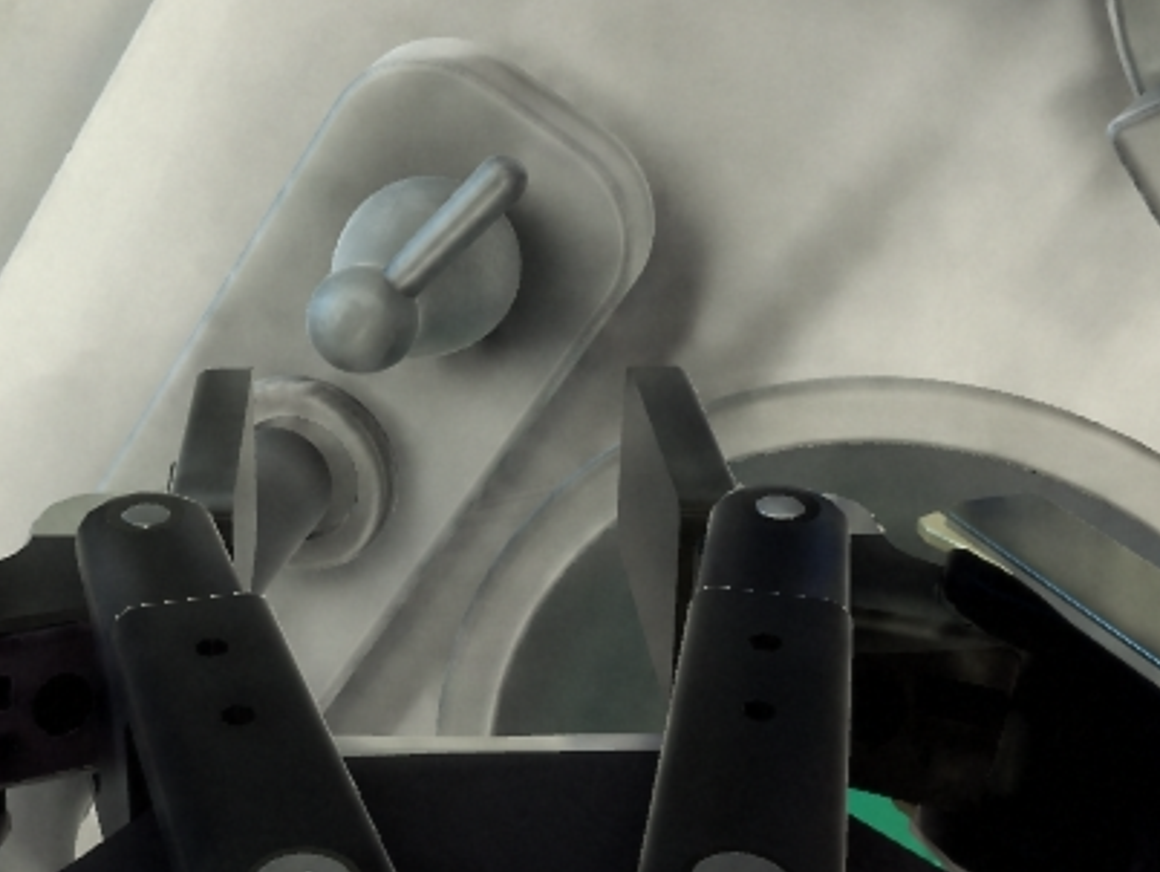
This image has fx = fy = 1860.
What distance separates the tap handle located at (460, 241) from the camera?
approx. 25.9 cm
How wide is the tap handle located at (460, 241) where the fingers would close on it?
approx. 2.9 cm
